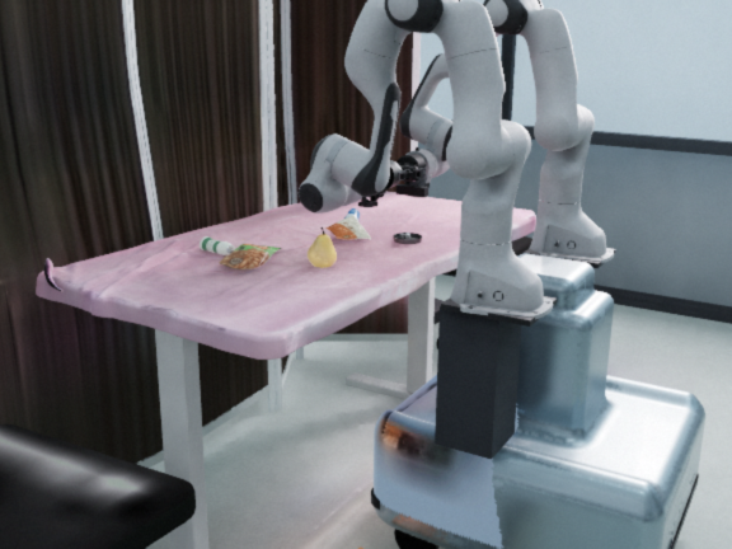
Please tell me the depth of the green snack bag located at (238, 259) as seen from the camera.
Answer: Maybe 2.03 metres.
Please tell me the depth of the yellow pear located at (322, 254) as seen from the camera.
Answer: Maybe 2.03 metres.
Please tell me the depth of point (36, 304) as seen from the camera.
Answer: Maybe 2.05 metres.
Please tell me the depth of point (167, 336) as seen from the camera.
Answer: Maybe 1.80 metres.
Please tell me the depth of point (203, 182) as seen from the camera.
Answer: Maybe 2.45 metres.
